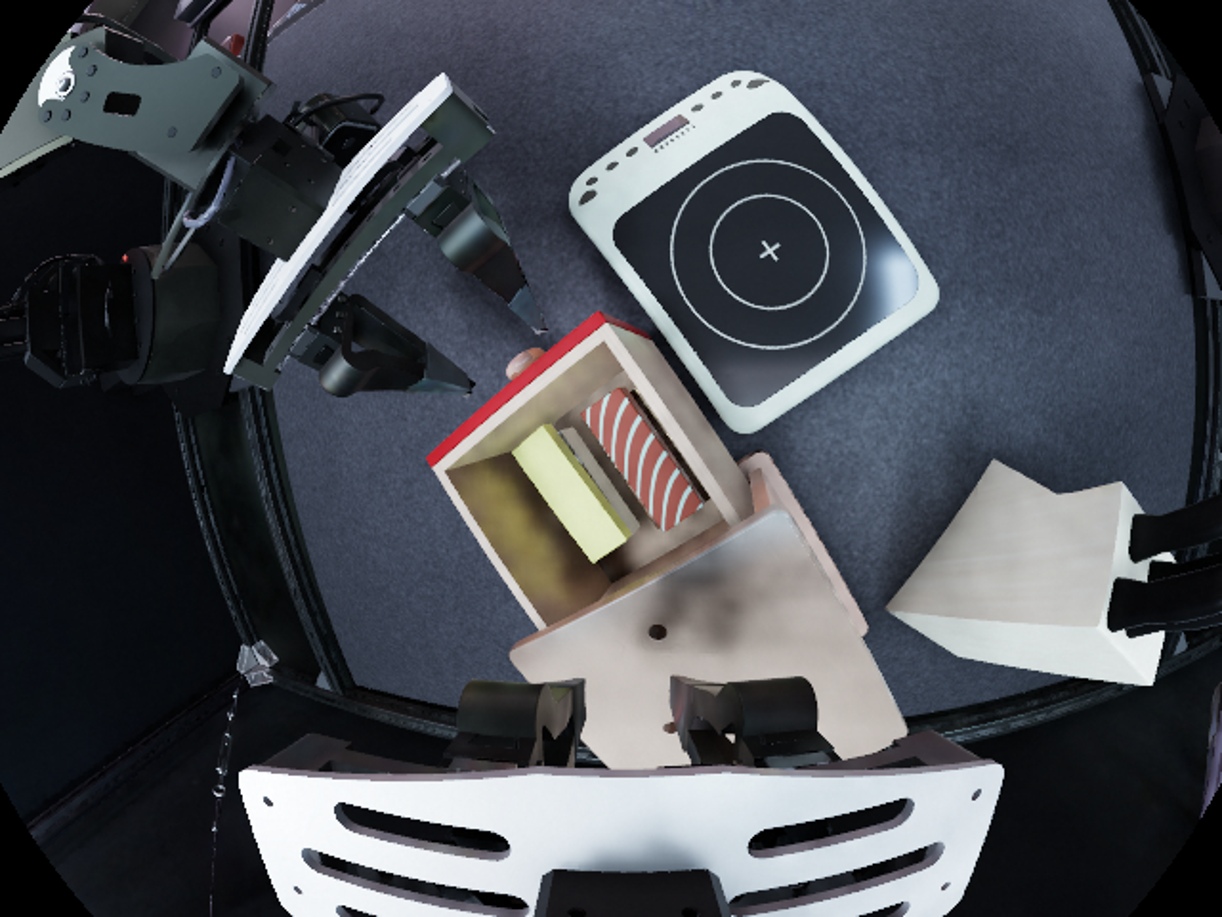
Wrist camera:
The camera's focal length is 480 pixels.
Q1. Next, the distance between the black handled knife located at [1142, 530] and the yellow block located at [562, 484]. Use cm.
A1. 29.8 centimetres

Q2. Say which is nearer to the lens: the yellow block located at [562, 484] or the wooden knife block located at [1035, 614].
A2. I'd say the wooden knife block.

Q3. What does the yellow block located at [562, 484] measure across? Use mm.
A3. It measures about 29 millimetres.

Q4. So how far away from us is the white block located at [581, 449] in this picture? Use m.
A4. The depth is 0.280 metres.

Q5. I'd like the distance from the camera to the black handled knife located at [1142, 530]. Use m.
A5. Depth: 0.110 metres.

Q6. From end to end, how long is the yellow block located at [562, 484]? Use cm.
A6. That's around 7.9 centimetres.

